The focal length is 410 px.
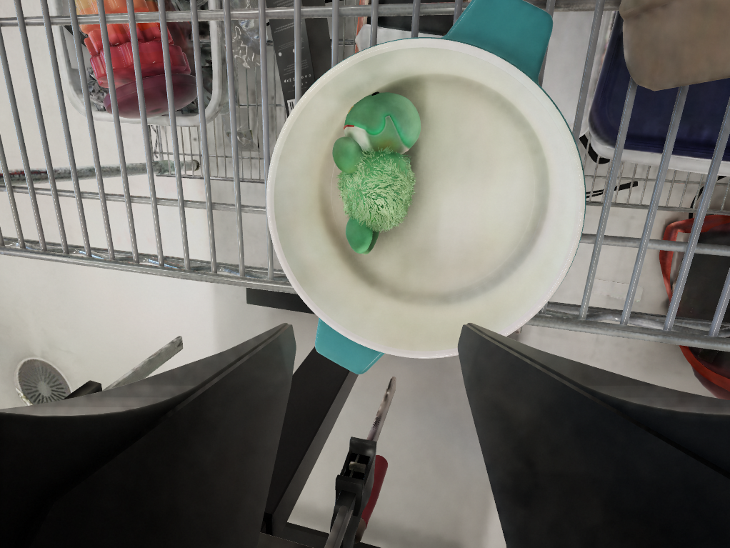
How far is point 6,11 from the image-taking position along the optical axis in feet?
3.456

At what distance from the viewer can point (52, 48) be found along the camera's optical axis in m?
0.250

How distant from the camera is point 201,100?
0.772 feet

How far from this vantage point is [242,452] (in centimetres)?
7.7

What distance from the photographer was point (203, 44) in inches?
28.56

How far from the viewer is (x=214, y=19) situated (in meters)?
0.224

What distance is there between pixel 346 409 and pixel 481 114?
1046 mm

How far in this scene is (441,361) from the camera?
3.368ft

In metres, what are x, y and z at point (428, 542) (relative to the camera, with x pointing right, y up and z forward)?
(0.183, -0.779, 1.199)

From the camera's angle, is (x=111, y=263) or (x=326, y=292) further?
(x=111, y=263)

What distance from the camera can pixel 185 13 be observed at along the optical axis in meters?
0.226

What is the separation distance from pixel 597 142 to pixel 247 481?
0.619 meters

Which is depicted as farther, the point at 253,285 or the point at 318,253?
the point at 253,285

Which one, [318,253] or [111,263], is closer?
[318,253]

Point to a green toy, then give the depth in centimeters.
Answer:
(380, 122), 17.7 centimeters

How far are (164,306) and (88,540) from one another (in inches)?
50.69

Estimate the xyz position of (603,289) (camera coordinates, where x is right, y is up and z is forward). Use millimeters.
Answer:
(508, -34, 883)

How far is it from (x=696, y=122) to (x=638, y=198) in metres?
0.362
